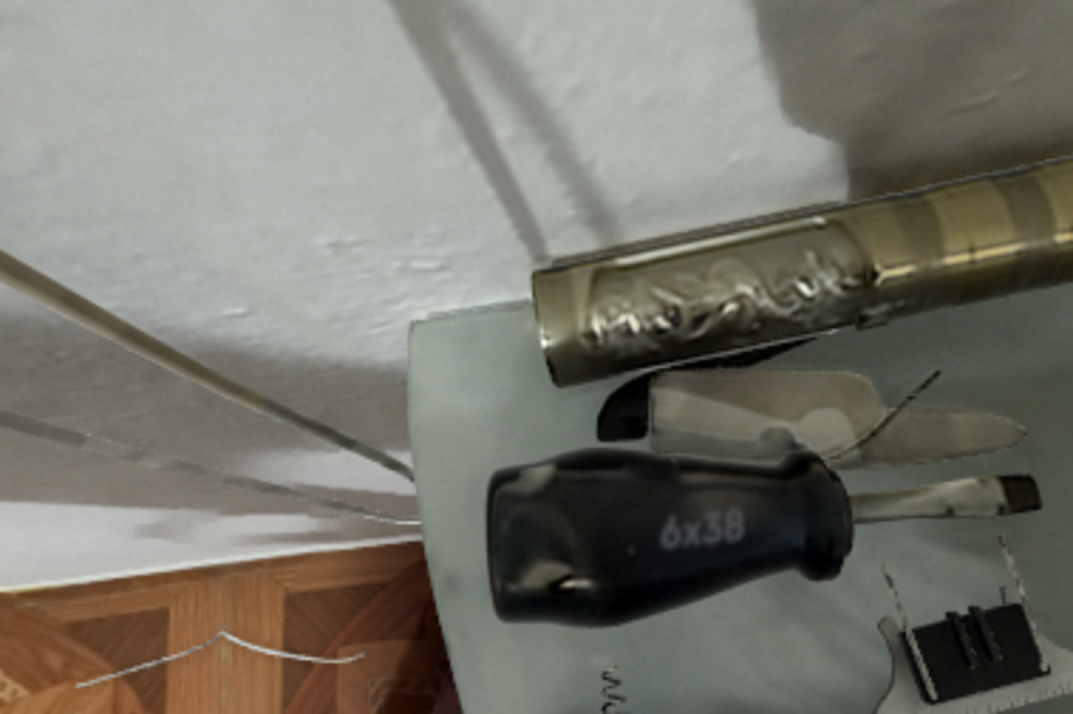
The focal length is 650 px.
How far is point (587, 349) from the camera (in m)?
0.111
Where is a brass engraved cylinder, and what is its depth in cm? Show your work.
Pixel: (896, 236)
Opposite edges: (845, 204), (871, 328)
Size in the image = √((871 − 845)² + (328 − 204)²) = 127 px
Actual size ≈ 2.2 cm
Distance = focal length × actual size ÷ size in the image = 650 × 2.2 ÷ 127 = 11.3 cm
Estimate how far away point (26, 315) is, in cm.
11.7
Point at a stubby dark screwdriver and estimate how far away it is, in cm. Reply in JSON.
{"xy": [621, 522], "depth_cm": 9.3}
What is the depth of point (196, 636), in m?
0.814
